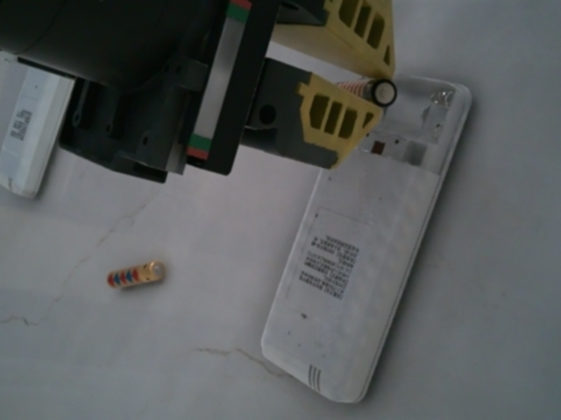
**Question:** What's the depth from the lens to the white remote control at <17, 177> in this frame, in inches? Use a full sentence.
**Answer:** The scene depth at the white remote control at <17, 177> is 21.2 inches.

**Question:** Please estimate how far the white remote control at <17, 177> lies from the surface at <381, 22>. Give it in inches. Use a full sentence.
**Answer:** Between the white remote control at <17, 177> and the surface at <381, 22>, the distance is 14.1 inches.

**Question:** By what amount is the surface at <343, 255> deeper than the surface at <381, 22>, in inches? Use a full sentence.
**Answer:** Subtracting the depth of the surface at <381, 22> from that of the surface at <343, 255> gives 1.6 inches.

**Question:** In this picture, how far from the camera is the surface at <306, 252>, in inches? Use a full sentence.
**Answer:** Relative to the camera, the surface at <306, 252> sits at a depth of 12.3 inches.

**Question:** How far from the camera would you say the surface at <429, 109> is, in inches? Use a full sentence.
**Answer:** The estimated depth of the surface at <429, 109> from the camera is 11.8 inches.

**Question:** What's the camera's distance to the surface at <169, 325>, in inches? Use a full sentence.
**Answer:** The camera sees the surface at <169, 325> at a depth of 15.8 inches.

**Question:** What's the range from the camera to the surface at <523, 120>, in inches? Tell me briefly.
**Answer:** The surface at <523, 120> is at a depth of 10.9 inches.

